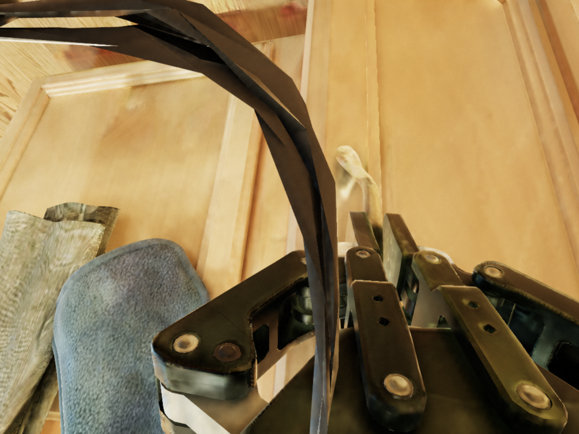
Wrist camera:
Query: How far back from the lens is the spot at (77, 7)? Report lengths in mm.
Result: around 31 mm
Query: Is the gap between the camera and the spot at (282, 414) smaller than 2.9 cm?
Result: no
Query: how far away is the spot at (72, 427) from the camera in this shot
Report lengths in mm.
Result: around 341 mm
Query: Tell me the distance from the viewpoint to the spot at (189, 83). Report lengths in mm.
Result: around 619 mm
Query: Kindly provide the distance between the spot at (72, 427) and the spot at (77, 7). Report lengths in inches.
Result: around 16.2 in
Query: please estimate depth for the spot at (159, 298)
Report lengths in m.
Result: around 0.405 m
